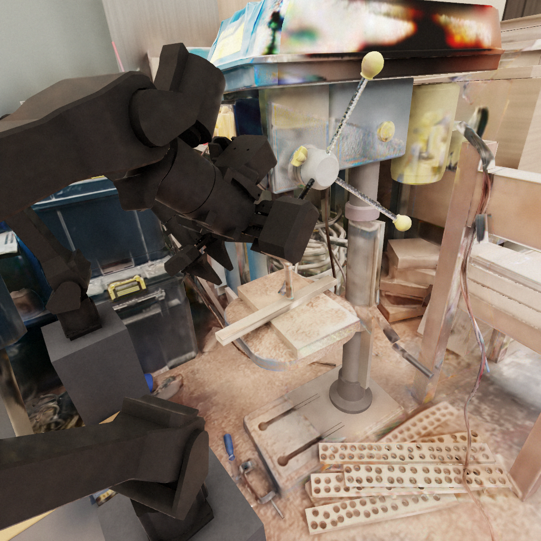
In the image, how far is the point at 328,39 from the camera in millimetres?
438

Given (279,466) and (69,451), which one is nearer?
(69,451)

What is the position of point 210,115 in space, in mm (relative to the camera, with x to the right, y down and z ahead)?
(-54, -139, 298)

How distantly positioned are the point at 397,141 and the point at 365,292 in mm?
335

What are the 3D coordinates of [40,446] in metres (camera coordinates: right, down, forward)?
(-0.142, 0.109, 0.206)

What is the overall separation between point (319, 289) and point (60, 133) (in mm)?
606

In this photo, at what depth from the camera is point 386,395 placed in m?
0.97

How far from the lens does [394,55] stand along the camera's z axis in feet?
1.60

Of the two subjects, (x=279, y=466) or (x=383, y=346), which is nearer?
(x=279, y=466)

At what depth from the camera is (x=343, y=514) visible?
29.55 inches

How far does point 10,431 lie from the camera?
0.72m

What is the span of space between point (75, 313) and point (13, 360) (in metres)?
0.63

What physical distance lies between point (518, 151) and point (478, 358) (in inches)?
26.73

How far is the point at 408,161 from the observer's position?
26.13 inches

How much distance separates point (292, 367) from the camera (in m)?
0.62

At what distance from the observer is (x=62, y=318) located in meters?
0.65
